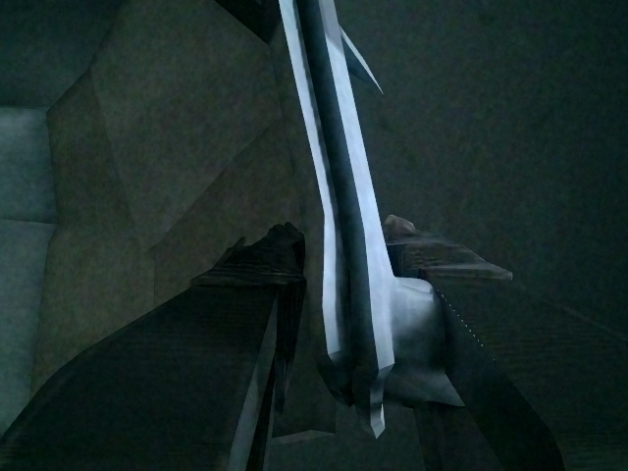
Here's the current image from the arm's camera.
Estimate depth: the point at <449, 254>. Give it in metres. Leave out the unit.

0.126

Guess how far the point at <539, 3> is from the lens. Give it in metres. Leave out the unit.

0.513

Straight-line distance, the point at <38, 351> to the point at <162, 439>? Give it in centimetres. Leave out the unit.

25.5

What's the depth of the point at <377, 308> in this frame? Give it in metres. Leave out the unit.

0.092

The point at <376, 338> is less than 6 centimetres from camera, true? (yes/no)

no

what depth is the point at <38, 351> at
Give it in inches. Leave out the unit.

12.4

